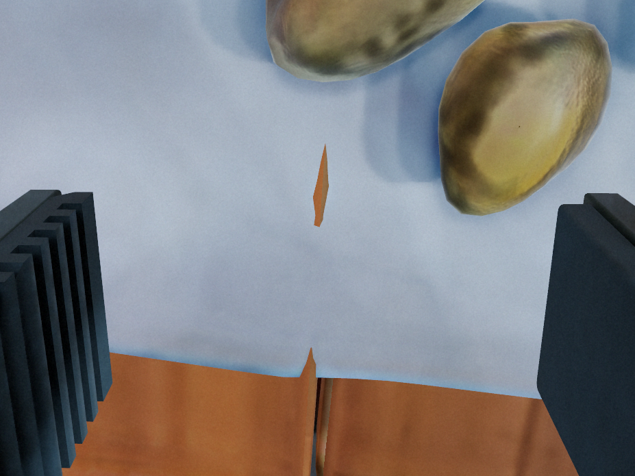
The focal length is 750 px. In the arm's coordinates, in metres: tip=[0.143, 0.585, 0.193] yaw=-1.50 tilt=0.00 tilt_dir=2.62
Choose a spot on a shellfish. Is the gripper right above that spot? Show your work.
Shellfish: at (535, 71)
Spot straight below the gripper: (323, 104)
Offset right in the image ~ 0.046 m
Offset up in the image ~ 0.011 m
Image right, in the arm's axes = (cos(yaw), sin(yaw)) = (cos(-1.50), sin(-1.50)) = (0.071, -0.997)
Image up, in the arm's axes = (-sin(yaw), cos(yaw)) = (0.997, 0.071)
Move = offset right * image right + offset up * image up = 0.046 * (0.071, -0.997) + 0.011 * (0.997, 0.071) = (0.014, -0.045) m
Goal = tip + move = (0.143, 0.585) + (0.014, -0.045) = (0.157, 0.540) m
Length of the move = sqrt(0.014**2 + (-0.045)**2) = 0.047 m
Lined up (within 0.02 m)? 0.047 >= 0.02, so no
